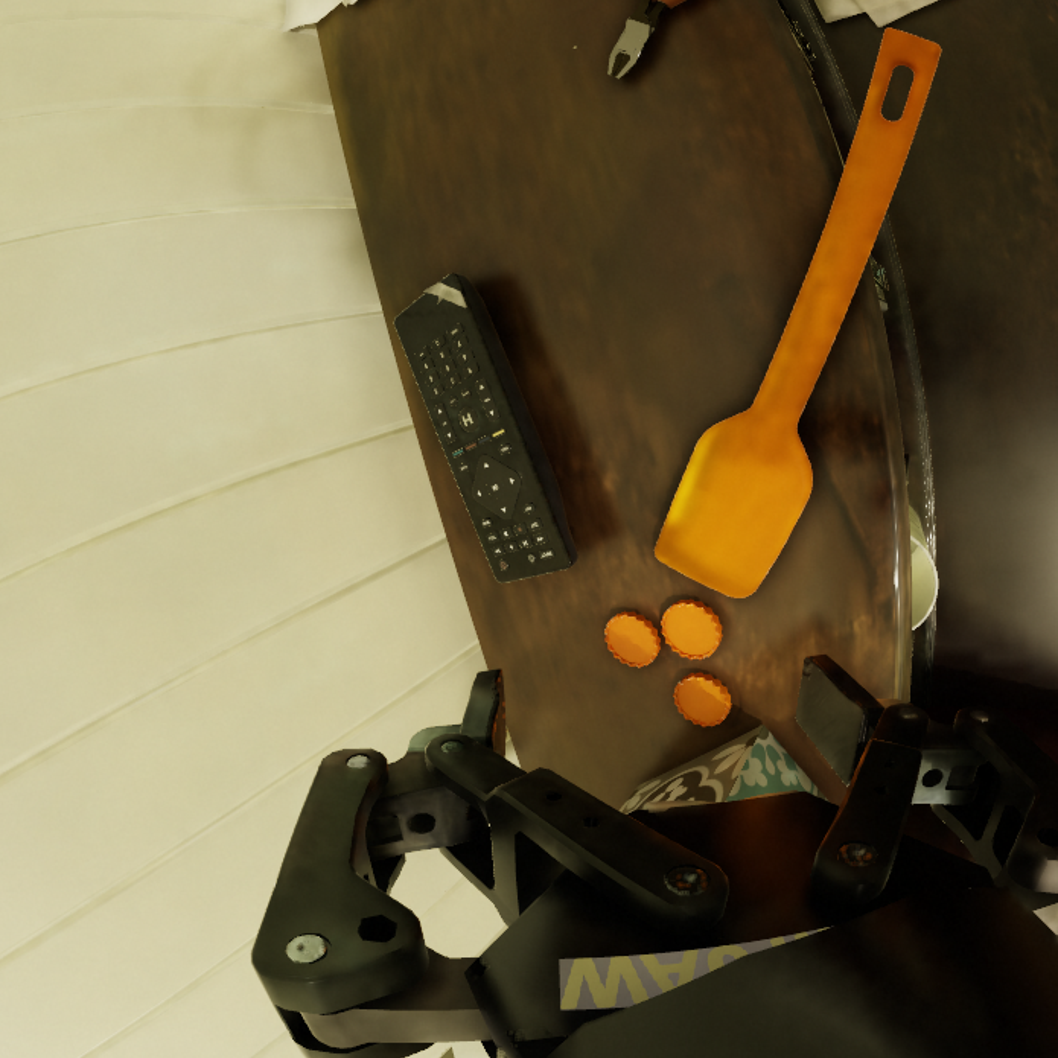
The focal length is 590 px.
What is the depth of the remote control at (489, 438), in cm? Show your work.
Physical size ≈ 16.1 cm
Edge pixels: (429, 287), (543, 573)
Apparent size = √((543 - 429)² + (573 - 287)²) = 308 px
Distance = focal length · physical size / apparent size = 590 · 16.1 / 308 = 30.8 cm
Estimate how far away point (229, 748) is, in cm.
28.1
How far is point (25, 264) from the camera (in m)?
0.187
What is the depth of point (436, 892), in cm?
38.8
